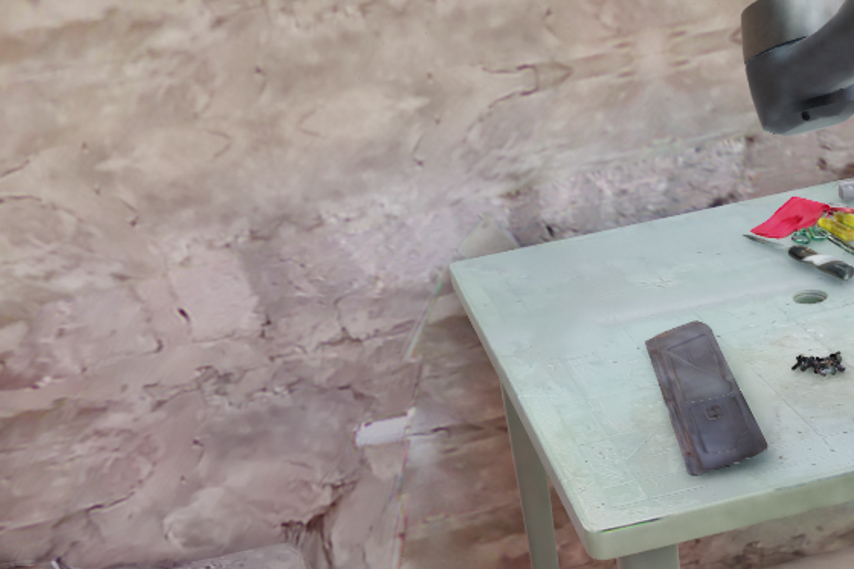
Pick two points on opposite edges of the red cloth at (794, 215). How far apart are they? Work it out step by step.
Real size ≈ 11.4 cm
Opposite edges: (753, 227), (829, 205)
Apparent size = √((829 − 753)² + (227 − 205)²) = 79 px
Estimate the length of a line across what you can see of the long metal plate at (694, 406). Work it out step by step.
Real size ≈ 8.4 cm
Opposite edges: (666, 408), (737, 384)
Apparent size = √((737 − 666)² + (408 − 384)²) = 75 px
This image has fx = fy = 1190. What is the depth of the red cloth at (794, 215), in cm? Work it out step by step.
Distance from the camera = focal length × real size ÷ apparent size = 1190 × 11.4 ÷ 79 = 171.7 cm
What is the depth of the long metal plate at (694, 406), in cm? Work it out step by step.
Distance from the camera = focal length × real size ÷ apparent size = 1190 × 8.4 ÷ 75 = 133.3 cm
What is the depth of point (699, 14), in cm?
181.6
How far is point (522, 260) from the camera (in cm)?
182.9
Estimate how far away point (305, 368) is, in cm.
188.7
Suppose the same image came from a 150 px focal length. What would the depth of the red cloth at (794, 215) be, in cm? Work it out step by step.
Distance from the camera = focal length × real size ÷ apparent size = 150 × 11.4 ÷ 79 = 21.6 cm
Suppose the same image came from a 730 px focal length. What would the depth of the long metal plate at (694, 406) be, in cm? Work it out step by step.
Distance from the camera = focal length × real size ÷ apparent size = 730 × 8.4 ÷ 75 = 81.8 cm
